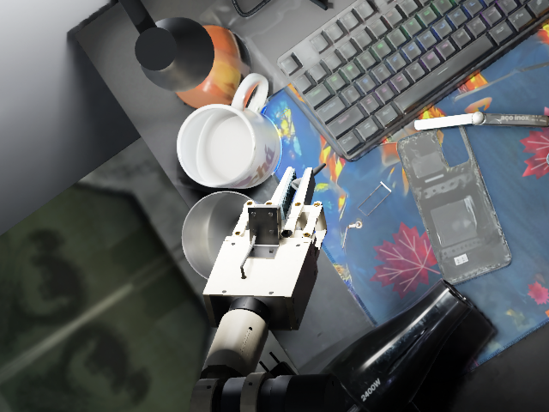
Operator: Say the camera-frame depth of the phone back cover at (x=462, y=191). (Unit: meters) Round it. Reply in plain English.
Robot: It's about 2.5 meters away.
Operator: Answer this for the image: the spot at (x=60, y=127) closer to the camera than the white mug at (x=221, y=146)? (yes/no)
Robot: no
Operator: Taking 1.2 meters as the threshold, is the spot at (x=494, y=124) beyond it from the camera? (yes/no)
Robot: yes
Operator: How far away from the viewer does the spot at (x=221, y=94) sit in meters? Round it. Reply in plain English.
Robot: Its depth is about 2.6 meters.
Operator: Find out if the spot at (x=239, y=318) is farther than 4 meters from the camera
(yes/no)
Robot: no
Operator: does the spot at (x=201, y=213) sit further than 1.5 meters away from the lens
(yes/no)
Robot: yes
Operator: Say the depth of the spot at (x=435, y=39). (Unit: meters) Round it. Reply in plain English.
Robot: 2.5 meters.
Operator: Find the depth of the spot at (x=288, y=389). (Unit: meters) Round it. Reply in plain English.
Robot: About 2.1 meters.
